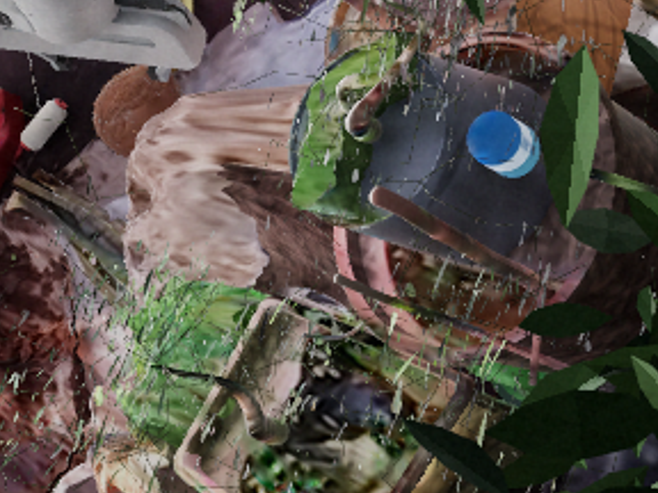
(1) Camera-to-pixel [540, 204] range?
A: 13 feet
B: 26 feet
Solution: A: 13 feet
(2) Quick check: how far is pixel [206, 357] from pixel [540, 204]?
A: 2 feet
B: 10 feet
C: 1 foot
D: 5 feet
Solution: C: 1 foot
(3) Give the depth of pixel [154, 238] relative to the camera.
A: 14 feet
B: 7 feet
Solution: A: 14 feet
(4) Which is the more distant of pixel [506, 430] and pixel [197, 85]?
A: pixel [197, 85]
B: pixel [506, 430]
Solution: A: pixel [197, 85]
(5) What's the distance to pixel [163, 110] from the camera position?
A: 9 feet
B: 23 feet
C: 14 feet
D: 38 feet
Solution: C: 14 feet
(6) Depth to pixel [336, 448], please.
A: 13 feet
B: 6 feet
Solution: A: 13 feet
(7) what is distance of pixel [206, 357] to the camera
A: 13 feet
B: 27 feet
C: 6 feet
Solution: A: 13 feet
